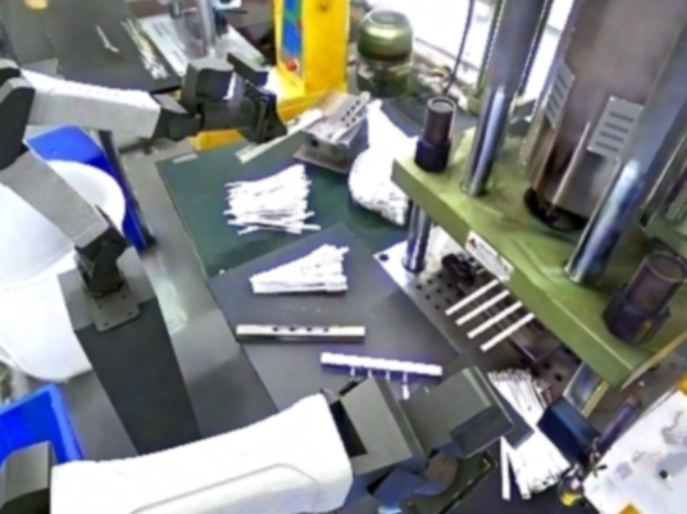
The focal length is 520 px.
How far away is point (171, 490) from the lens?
0.34 meters

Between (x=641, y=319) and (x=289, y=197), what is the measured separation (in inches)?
30.71

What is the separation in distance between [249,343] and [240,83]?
0.44m

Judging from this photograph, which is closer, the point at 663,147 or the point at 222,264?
the point at 663,147

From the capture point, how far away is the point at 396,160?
82.5 centimetres

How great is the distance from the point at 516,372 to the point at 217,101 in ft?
2.13

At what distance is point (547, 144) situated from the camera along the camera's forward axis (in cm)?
67.5

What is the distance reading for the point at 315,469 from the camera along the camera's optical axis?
1.207 ft

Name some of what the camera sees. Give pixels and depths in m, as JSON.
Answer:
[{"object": "metal bar", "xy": [241, 334], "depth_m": 0.882}]

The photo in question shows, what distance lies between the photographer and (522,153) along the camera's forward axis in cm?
73.5

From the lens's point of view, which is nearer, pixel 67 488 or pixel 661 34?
pixel 67 488

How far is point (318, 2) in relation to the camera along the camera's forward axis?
1.39 meters

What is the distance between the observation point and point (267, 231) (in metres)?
1.15

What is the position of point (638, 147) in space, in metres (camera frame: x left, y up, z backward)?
(-0.299, 0.113, -0.519)

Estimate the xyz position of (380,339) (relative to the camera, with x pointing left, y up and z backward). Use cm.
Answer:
(-6.2, -13.2, -90.5)

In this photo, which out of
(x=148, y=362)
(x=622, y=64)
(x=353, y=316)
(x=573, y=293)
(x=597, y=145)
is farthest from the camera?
(x=148, y=362)

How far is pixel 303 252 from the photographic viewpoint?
3.362 ft

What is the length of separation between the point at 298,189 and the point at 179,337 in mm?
1068
